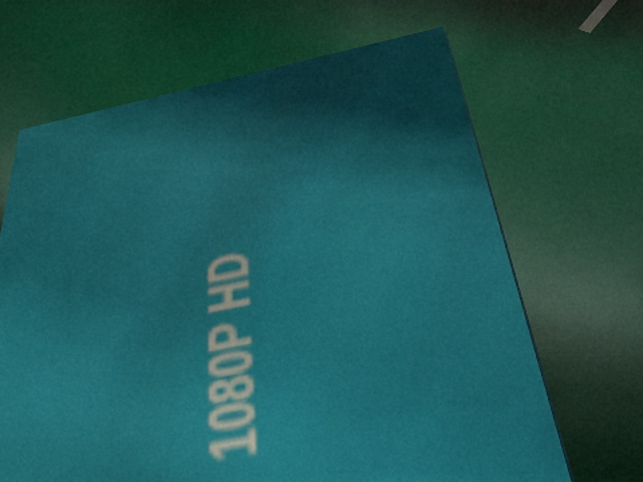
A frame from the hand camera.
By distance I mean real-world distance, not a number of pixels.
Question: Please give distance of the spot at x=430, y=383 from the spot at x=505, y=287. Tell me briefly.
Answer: ~0.023 metres

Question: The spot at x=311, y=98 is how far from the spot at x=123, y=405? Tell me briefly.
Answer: About 0.079 metres apart.

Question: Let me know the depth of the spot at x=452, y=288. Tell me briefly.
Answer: I'd say 0.138 metres.

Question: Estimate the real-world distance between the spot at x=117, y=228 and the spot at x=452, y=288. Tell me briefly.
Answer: Around 0.075 metres.

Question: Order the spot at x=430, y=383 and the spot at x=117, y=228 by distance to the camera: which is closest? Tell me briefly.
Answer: Should be the spot at x=430, y=383.

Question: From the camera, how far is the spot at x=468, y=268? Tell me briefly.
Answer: Close to 0.139 metres.

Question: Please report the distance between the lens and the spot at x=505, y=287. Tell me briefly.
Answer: Close to 0.136 metres.

